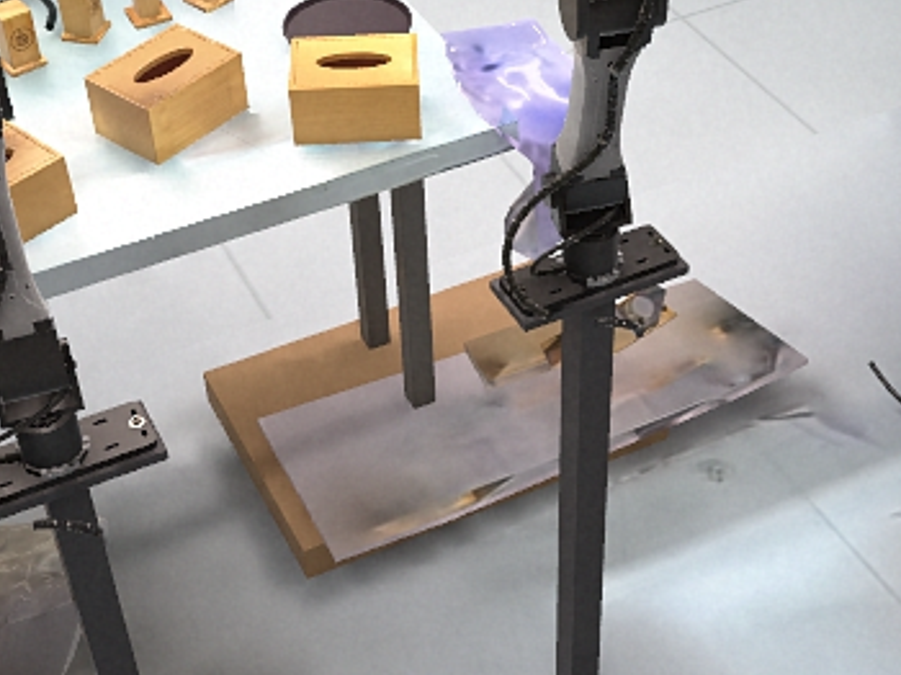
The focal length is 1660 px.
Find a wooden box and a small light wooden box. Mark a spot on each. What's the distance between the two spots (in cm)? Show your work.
Wooden box: pixel (351, 122), depth ≈ 205.9 cm
Small light wooden box: pixel (148, 14), depth ≈ 230.3 cm
Gap across the image ≈ 35.0 cm
Depth gap = 230.3 − 205.9 = 24.4 cm
Straight-line distance = √(gap across the image² + depth gap²) = √(35.0² + 24.4²) = 42.7 cm
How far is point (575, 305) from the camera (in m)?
1.82
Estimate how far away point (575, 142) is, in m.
1.72
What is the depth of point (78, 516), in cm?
170.7
